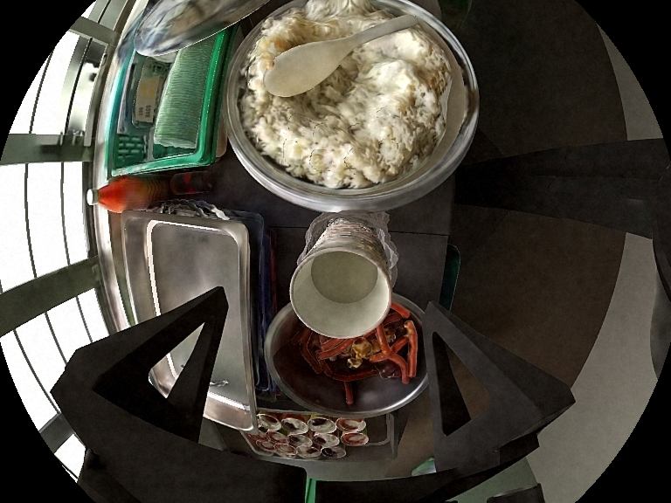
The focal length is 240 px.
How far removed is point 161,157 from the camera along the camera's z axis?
0.413 metres

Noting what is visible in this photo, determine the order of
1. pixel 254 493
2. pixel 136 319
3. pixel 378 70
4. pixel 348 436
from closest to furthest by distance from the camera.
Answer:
pixel 254 493 < pixel 378 70 < pixel 136 319 < pixel 348 436

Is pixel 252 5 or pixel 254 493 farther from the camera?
pixel 252 5

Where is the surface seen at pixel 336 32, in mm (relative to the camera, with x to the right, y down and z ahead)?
(2, -370, 285)

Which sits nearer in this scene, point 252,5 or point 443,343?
point 443,343

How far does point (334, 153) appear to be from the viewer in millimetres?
309

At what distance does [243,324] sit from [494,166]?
770 mm

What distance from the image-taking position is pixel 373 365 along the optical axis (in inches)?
21.89

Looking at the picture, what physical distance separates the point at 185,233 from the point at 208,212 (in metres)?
0.069

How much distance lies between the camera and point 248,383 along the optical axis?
0.409 meters

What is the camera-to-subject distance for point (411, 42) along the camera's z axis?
252mm

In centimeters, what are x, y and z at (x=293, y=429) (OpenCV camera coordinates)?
(-12.9, 55.3, 59.5)

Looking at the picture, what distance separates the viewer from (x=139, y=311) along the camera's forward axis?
419 millimetres

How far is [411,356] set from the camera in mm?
476

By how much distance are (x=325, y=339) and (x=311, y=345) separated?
3.39 inches

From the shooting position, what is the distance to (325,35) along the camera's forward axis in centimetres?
29.1

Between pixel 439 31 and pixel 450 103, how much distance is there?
0.486 ft
